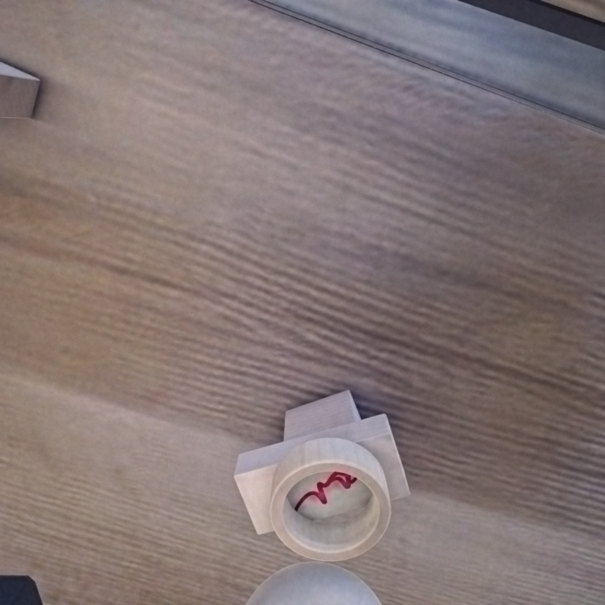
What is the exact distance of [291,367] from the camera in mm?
243

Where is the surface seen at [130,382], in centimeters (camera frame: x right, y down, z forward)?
(-7.6, 3.6, 24.6)

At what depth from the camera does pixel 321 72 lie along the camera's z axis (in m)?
0.206

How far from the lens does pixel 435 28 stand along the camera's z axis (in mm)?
194

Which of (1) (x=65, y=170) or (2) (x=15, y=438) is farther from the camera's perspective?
(2) (x=15, y=438)

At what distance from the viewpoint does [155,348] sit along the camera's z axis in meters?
0.241

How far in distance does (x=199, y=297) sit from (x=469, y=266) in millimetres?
113

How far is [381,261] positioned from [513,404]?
89 millimetres

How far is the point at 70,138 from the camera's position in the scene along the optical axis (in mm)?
215

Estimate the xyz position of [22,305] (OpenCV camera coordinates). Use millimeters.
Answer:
(-119, 1, 236)

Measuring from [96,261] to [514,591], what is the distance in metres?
0.256

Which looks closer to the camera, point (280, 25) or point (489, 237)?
point (280, 25)

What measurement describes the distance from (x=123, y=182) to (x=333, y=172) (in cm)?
8.3

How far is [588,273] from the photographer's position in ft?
0.748

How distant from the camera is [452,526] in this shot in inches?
10.49

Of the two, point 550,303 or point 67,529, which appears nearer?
point 550,303

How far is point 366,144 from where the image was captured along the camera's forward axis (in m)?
0.214
